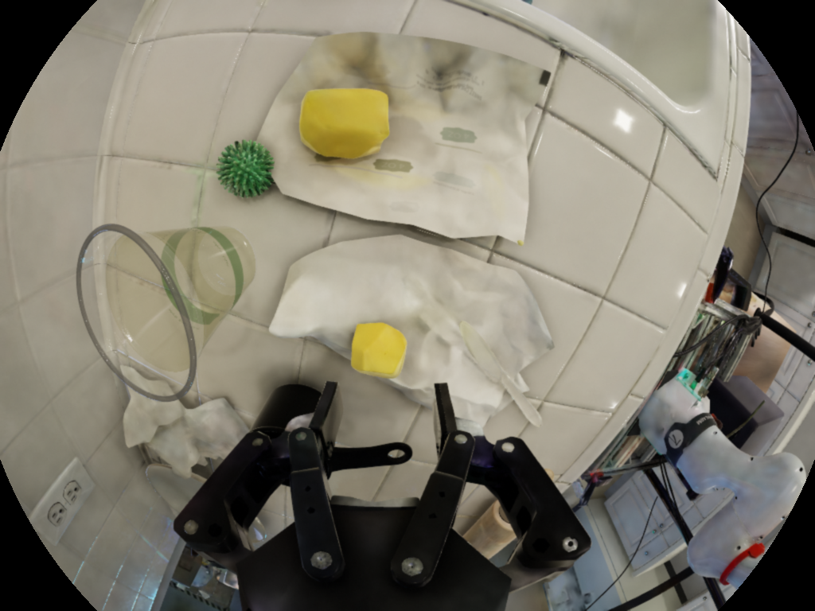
What's the range from the camera to the yellow chunk at [388, 351]? No need to be exact.
7 inches

How much is the distance from the yellow chunk at [388, 351] to the green spiky ball at [235, 173]? No need to be exact.
6 inches

